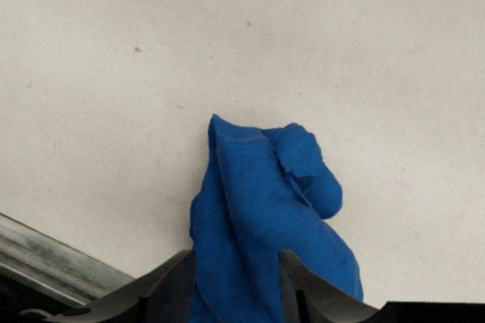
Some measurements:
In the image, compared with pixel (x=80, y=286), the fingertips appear higher.
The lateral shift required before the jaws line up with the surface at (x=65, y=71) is 16.9 centimetres left.
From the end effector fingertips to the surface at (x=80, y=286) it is 26.7 centimetres.
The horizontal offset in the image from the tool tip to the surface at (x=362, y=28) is 10.6 centimetres right.
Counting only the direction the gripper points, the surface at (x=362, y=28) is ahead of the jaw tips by 20.6 centimetres.
